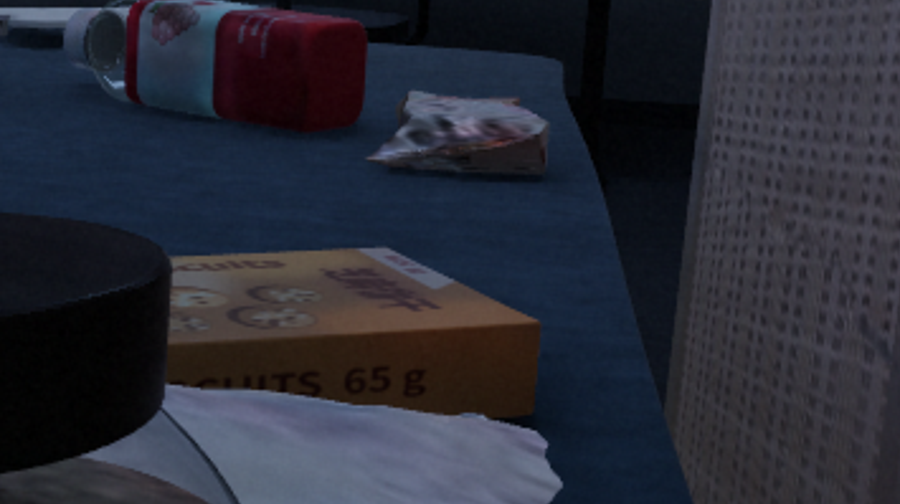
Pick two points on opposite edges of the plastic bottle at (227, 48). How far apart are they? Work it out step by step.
Actual size ≈ 6.7 cm
Opposite edges: (218, 118), (234, 2)
Size in pixels = √((234 − 218)² + (118 − 2)²) = 117 px
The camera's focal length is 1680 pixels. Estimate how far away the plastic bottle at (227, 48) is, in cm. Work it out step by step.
Distance = focal length × actual size ÷ size in pixels = 1680 × 6.7 ÷ 117 = 96.2 cm
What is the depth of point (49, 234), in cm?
23.0
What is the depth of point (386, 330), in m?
0.443
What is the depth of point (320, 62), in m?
0.898
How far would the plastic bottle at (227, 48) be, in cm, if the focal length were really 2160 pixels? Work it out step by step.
Distance = focal length × actual size ÷ size in pixels = 2160 × 6.7 ÷ 117 = 123.7 cm
